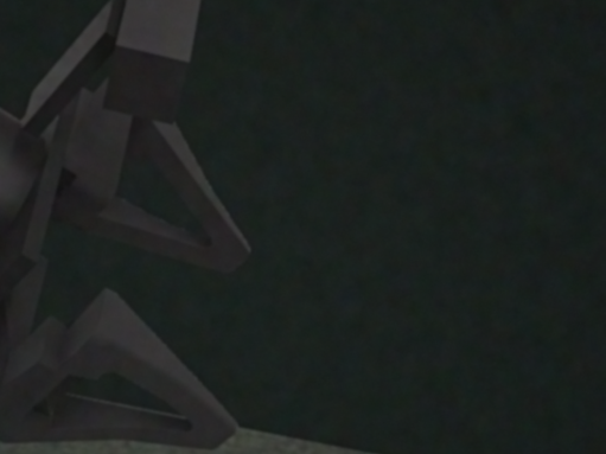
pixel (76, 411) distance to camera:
489 mm
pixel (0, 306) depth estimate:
494 mm
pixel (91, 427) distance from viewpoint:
486 mm
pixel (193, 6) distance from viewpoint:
454 mm
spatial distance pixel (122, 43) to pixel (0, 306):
113 mm
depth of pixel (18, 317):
494 mm
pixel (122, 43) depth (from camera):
431 mm
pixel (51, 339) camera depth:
460 mm
